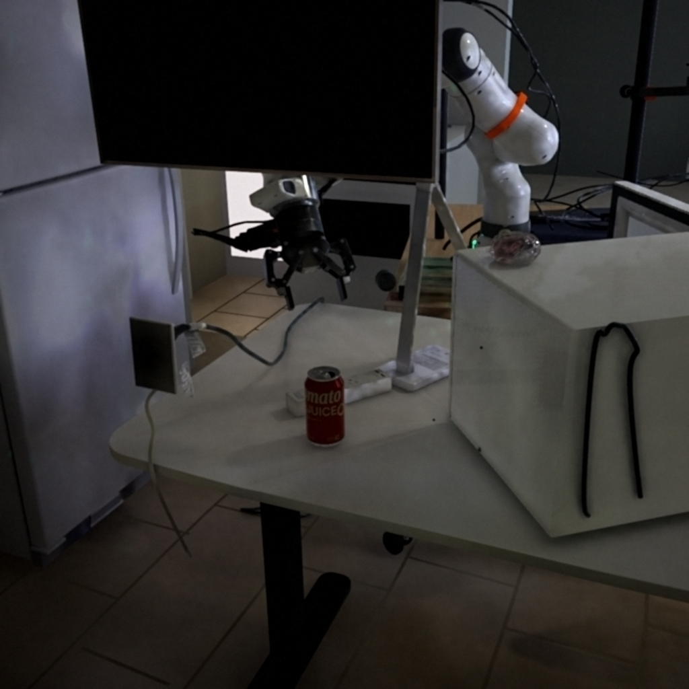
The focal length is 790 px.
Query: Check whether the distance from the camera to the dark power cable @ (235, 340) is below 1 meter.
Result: No.
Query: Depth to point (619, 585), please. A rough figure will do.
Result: 1.0 meters or so.
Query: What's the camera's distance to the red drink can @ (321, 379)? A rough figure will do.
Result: Estimated at 1.3 meters.
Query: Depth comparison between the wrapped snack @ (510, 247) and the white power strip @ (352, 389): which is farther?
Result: Farther: the white power strip
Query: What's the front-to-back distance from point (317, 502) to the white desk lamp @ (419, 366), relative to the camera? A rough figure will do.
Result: About 0.4 meters further away.
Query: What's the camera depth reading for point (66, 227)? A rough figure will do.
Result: Somewhere near 2.0 meters.
